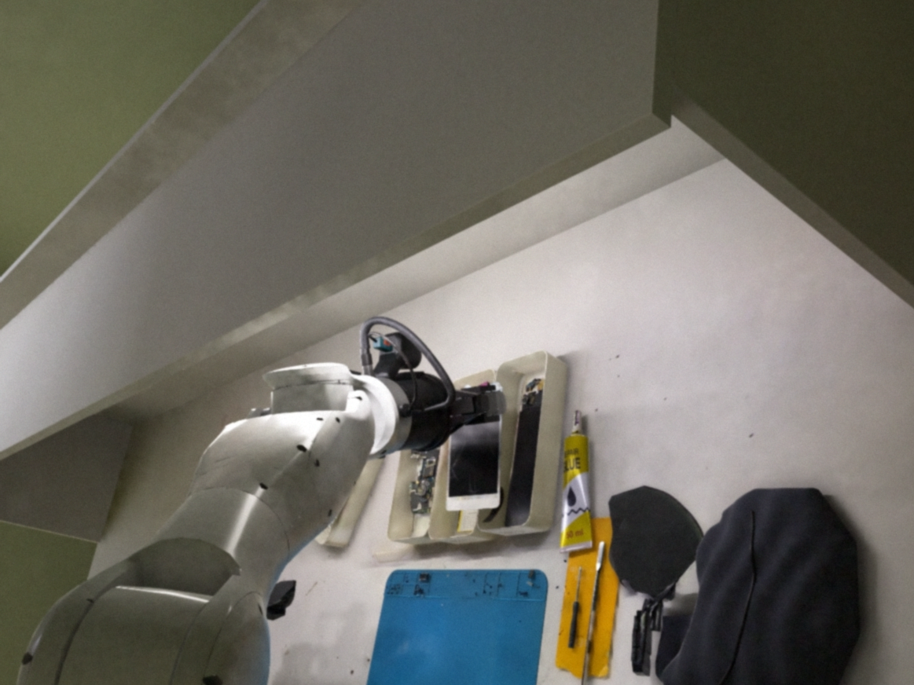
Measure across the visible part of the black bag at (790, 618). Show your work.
Physical size ≈ 13.5 cm
Edge pixels: (697, 580), (855, 646)
Size in the image = √((855 - 697)² + (646 - 580)²) = 171 px
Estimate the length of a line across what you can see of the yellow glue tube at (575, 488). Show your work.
Physical size ≈ 12.4 cm
Edge pixels: (575, 433), (575, 550)
Size in the image = 550 - 433 = 117 px
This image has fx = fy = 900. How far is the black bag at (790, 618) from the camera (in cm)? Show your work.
Depth = focal length · physical size / size in the image = 900 · 13.5 / 171 = 71.1 cm
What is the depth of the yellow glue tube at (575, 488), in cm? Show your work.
Depth = focal length · physical size / size in the image = 900 · 12.4 / 117 = 95.4 cm
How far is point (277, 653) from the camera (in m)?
1.318
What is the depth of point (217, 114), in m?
1.011
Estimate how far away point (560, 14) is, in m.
0.549
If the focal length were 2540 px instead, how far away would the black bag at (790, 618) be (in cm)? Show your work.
Depth = focal length · physical size / size in the image = 2540 · 13.5 / 171 = 200.5 cm
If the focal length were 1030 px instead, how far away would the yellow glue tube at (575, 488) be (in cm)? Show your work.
Depth = focal length · physical size / size in the image = 1030 · 12.4 / 117 = 109.2 cm
